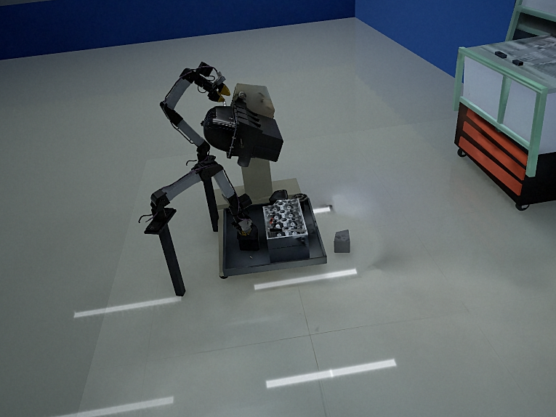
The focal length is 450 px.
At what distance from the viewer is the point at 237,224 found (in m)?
2.519

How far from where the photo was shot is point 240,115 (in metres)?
2.332

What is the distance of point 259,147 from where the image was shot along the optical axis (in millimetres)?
2307

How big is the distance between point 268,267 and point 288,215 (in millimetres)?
358

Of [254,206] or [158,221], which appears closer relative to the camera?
[158,221]

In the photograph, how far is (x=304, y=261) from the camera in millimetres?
2503

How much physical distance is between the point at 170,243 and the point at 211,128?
24.91 inches

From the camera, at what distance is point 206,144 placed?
106.31 inches

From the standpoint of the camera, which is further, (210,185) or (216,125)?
(210,185)

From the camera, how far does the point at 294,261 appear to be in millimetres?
2500

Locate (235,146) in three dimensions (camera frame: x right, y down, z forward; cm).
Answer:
(-21.8, -31.6, 229.2)

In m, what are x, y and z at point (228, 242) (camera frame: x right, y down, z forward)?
(-0.304, 0.208, 2.775)

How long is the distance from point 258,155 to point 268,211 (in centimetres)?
51.2

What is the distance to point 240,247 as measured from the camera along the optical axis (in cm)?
267.9

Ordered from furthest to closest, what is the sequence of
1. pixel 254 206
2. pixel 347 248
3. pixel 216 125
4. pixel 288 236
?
pixel 254 206 → pixel 347 248 → pixel 288 236 → pixel 216 125

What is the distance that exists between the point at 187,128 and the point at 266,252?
852mm

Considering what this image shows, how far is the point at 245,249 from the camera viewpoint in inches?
105.52

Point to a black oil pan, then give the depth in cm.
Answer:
(219, 137), 222.0 cm
